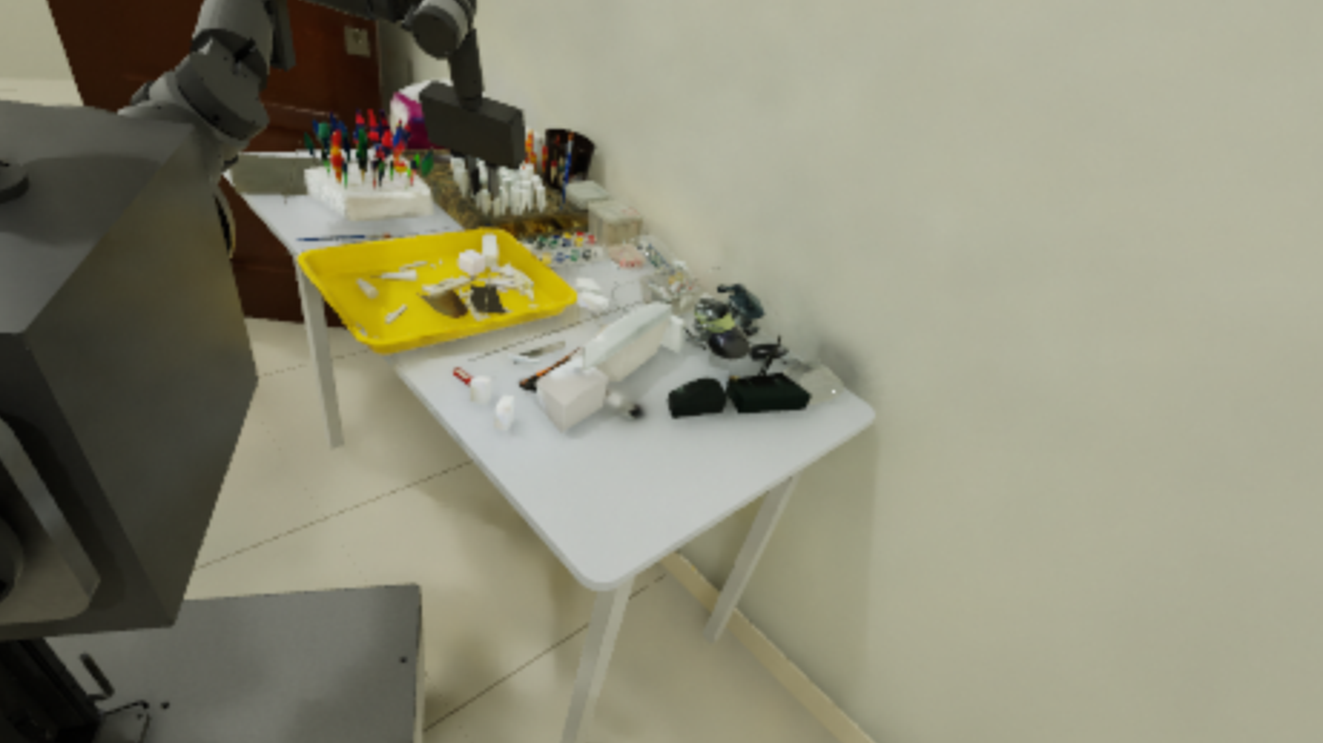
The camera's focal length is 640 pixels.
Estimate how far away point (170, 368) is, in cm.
44.6
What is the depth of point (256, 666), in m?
0.97
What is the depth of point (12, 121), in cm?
43.3
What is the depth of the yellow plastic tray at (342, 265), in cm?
98.4
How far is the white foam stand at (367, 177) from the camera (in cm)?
117.1
